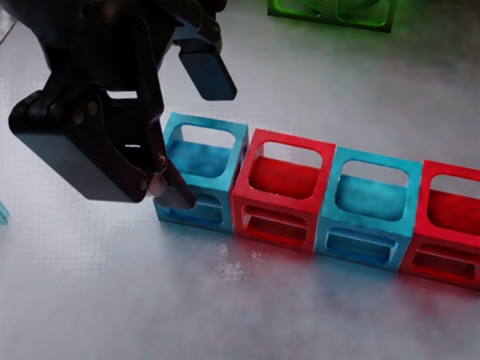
I'm about to grab the turquoise cube at <353, 212>. How wide is it? Use a full sentence. The true width of the turquoise cube at <353, 212> is 0.045 metres.
Who's closer to the camera, the green block at <349, 7> or the red hollow block at <451, 225>? Use a full sentence. Between the green block at <349, 7> and the red hollow block at <451, 225>, the lens is nearest to the red hollow block.
How far back from the lens is the red cube at <303, 193>? Use a full sentence. The distance between the camera and the red cube at <303, 193> comes out to 0.305 metres.
